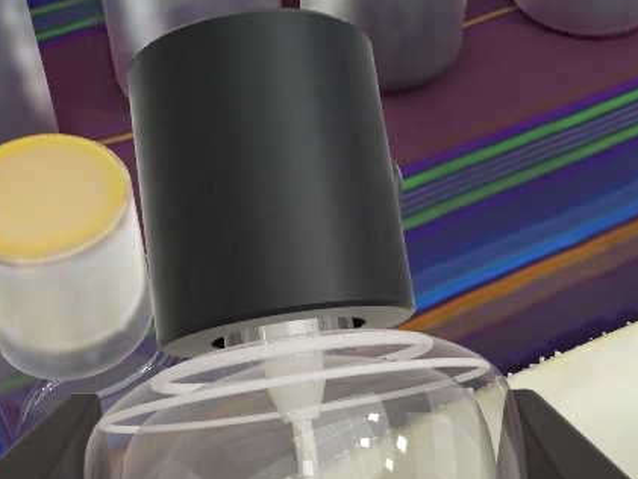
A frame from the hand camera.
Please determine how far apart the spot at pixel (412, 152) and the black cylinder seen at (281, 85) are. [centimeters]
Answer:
21.5 cm
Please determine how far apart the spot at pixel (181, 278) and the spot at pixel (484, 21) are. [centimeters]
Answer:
27.4 cm
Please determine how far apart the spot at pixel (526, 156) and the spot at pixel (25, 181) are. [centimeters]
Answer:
16.8 cm
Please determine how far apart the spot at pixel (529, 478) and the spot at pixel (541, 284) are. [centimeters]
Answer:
18.8 cm
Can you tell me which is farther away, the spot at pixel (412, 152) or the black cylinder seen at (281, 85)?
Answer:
The spot at pixel (412, 152)
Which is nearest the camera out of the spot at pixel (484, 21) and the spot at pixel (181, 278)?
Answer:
The spot at pixel (181, 278)
